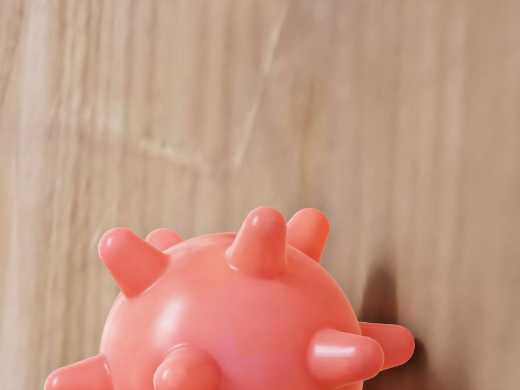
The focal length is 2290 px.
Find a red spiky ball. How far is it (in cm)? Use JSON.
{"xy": [205, 334], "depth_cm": 41.9}
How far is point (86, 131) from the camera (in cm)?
53.8
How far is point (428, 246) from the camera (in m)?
0.452
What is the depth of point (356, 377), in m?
0.418
